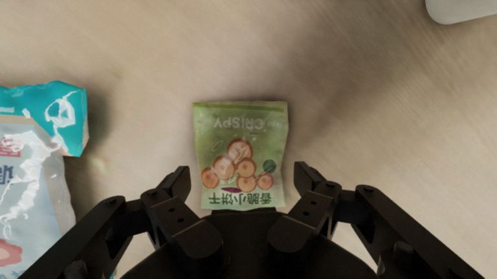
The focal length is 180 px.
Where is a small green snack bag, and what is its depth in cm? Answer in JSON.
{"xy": [246, 144], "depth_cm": 16.1}
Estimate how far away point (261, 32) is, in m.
0.165
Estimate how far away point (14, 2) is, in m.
0.151
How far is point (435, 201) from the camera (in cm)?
22.1
